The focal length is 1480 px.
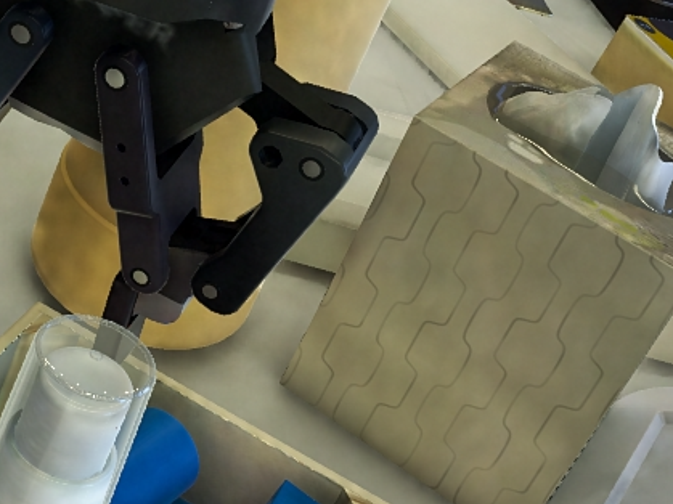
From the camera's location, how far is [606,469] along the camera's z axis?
597mm

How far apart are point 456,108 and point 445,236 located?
47mm

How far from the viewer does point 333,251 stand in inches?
26.00

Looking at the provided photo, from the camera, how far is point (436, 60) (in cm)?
87.8

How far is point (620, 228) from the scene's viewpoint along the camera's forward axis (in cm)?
50.9

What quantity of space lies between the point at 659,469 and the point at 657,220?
12.2 cm

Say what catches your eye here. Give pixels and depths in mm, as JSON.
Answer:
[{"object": "tissue box", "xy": [460, 321], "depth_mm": 541}]

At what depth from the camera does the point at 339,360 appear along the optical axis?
57.0 cm

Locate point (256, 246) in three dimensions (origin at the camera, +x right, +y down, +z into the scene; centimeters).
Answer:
(-1.9, -0.1, 34.9)

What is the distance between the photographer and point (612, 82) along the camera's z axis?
942mm

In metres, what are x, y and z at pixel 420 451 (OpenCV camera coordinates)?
(0.030, 0.075, 0.569)

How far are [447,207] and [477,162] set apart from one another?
0.069ft

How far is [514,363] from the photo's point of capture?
1.765ft

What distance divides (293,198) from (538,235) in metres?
0.195

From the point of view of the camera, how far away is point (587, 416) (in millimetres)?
534
